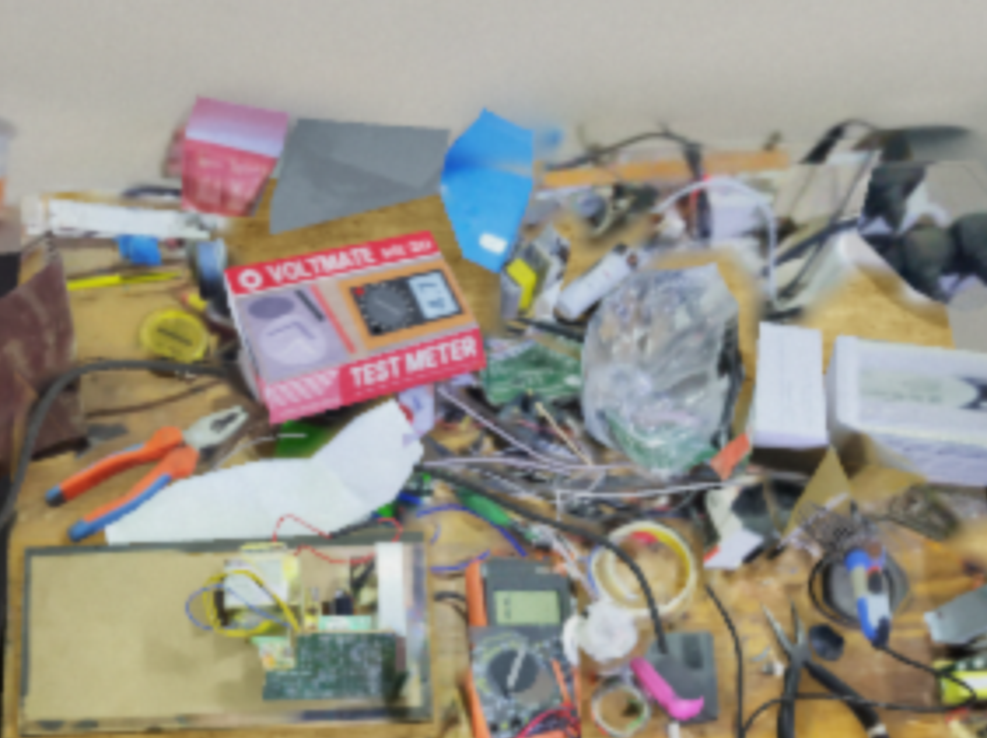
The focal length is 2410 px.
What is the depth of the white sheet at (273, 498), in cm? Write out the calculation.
Actual span ≈ 25.0 cm
Edges: (161, 541), (420, 444)
Span in pixels = sqrt((420 - 161)^2 + (541 - 444)^2) = 277 px
Depth = focal length * actual span / span in pixels = 2410 * 25.0 / 277 = 217.5 cm
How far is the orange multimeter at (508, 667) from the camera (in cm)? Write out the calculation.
Actual span ≈ 9.2 cm
Edges: (469, 669), (577, 665)
Span in pixels = sqrt((577 - 469)^2 + (669 - 665)^2) = 108 px
Depth = focal length * actual span / span in pixels = 2410 * 9.2 / 108 = 205.3 cm
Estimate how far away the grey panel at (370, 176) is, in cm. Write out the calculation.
Actual span ≈ 14.9 cm
Edges: (280, 176), (440, 176)
Span in pixels = 440 - 280 = 160 px
Depth = focal length * actual span / span in pixels = 2410 * 14.9 / 160 = 224.4 cm
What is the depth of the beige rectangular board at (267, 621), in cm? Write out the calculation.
Actual span ≈ 36.1 cm
Edges: (21, 631), (429, 616)
Span in pixels = sqrt((429 - 21)^2 + (631 - 616)^2) = 408 px
Depth = focal length * actual span / span in pixels = 2410 * 36.1 / 408 = 213.2 cm
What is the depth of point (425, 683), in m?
2.09
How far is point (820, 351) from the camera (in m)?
2.12
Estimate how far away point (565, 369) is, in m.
2.21
